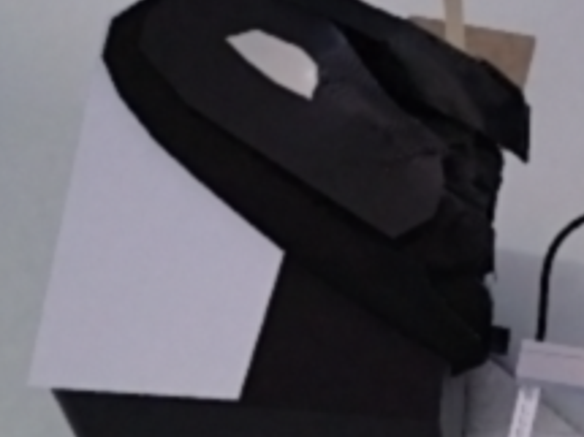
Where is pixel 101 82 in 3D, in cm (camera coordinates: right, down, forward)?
(-20.3, -14.6, 218.6)

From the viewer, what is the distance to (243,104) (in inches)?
82.79

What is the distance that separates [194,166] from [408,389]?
0.34 m

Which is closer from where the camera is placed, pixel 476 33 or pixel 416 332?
pixel 416 332

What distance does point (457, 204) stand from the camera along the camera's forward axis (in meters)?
2.01

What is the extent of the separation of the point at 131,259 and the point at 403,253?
0.938ft

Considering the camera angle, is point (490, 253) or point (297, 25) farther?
point (297, 25)

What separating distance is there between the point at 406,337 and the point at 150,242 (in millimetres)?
287

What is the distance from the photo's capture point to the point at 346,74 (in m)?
2.10

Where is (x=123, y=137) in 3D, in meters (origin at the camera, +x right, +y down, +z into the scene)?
(-0.177, -0.086, 2.149)

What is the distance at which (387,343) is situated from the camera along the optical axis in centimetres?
199.9

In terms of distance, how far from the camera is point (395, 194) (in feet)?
6.58

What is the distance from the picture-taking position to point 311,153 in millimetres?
2053

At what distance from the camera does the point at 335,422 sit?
198.6cm

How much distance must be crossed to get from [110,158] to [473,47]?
0.76 m

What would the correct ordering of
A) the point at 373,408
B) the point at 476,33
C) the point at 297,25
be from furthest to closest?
the point at 476,33, the point at 297,25, the point at 373,408

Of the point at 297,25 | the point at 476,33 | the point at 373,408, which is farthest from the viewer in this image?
the point at 476,33

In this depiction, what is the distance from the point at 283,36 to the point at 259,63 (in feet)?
0.15

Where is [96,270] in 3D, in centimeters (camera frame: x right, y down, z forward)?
(-19.9, 5.3, 207.2)

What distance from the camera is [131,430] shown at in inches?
81.77

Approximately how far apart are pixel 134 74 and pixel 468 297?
0.45 meters

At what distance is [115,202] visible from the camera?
83.07 inches
